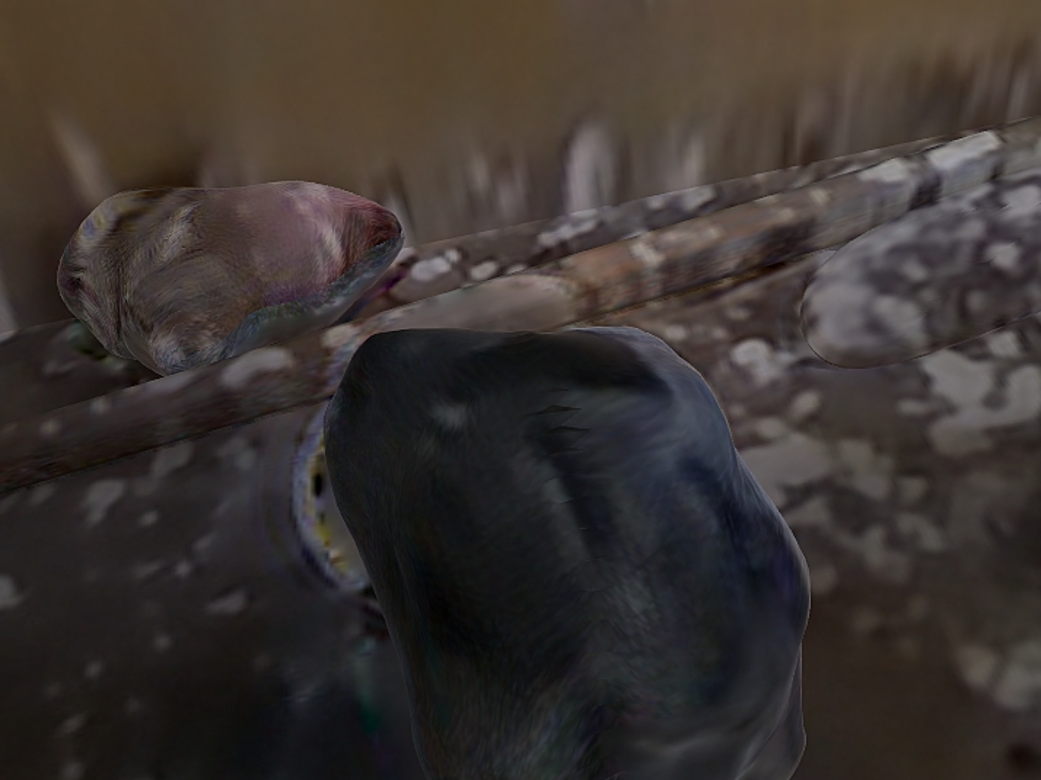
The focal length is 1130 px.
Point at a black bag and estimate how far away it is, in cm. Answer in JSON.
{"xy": [591, 626], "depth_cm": 27.5}
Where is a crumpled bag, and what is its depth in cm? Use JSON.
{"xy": [197, 287], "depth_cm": 61.1}
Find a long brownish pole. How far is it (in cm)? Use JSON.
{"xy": [158, 406], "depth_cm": 61.8}
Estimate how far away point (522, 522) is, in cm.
28.1
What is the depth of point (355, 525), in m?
0.340
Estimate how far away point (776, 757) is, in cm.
34.9
